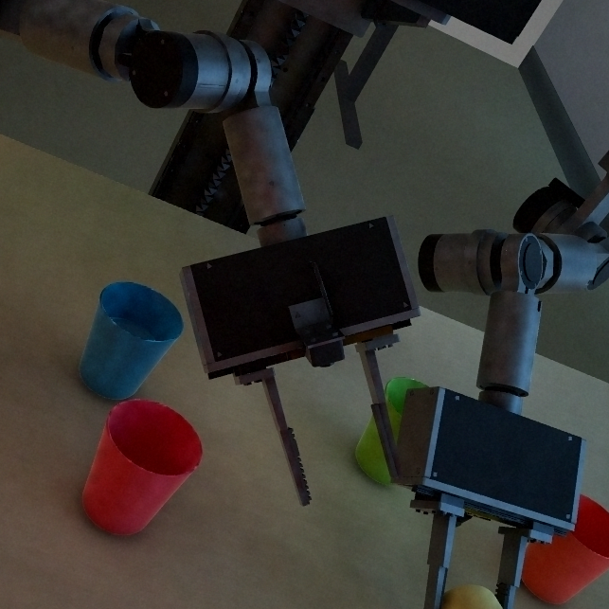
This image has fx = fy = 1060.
est. distance the blue plastic cup at pixel (121, 331) to the surface at (496, 537) - 0.427m.
the red plastic cup at pixel (130, 477) camera distance - 0.763m.
the blue plastic cup at pixel (121, 331)/the surface at (189, 173) farther from lens - The surface at (189, 173).
depth reading for the surface at (313, 94) - 1.344m.
